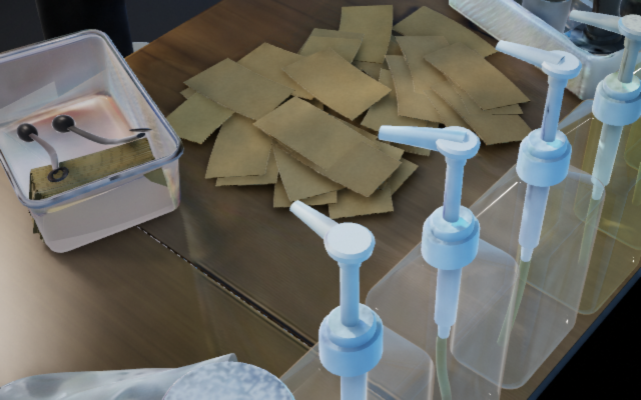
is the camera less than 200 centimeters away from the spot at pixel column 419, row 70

Yes.

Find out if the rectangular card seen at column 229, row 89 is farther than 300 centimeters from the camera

No.

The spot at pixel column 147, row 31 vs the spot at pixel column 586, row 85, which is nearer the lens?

The spot at pixel column 586, row 85.

